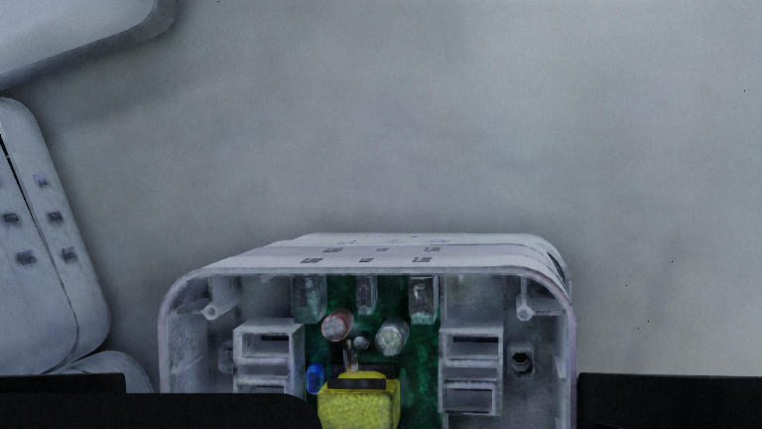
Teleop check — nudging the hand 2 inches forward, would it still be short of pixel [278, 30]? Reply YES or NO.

YES

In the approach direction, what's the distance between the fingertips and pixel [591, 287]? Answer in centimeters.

roughly 9 centimeters

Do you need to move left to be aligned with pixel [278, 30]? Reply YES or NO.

YES

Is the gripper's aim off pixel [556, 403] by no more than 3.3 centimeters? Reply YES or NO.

NO

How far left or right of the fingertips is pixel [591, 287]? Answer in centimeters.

7 centimeters right

